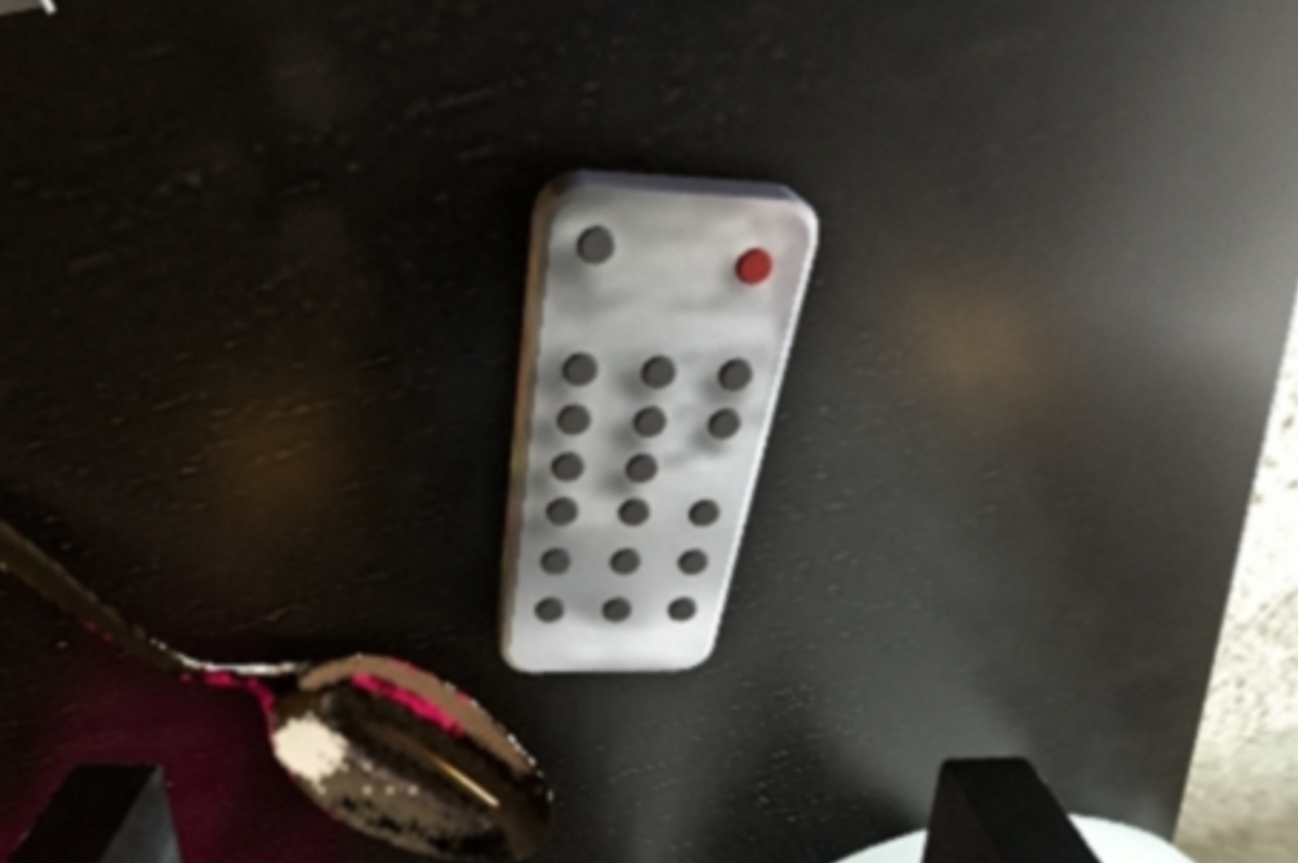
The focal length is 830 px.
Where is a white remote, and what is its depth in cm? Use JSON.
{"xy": [690, 258], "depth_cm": 12.7}
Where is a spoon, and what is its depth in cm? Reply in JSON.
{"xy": [358, 744], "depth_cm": 18.1}
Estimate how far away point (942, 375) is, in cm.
15.5
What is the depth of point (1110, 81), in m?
0.131
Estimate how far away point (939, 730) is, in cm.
20.6
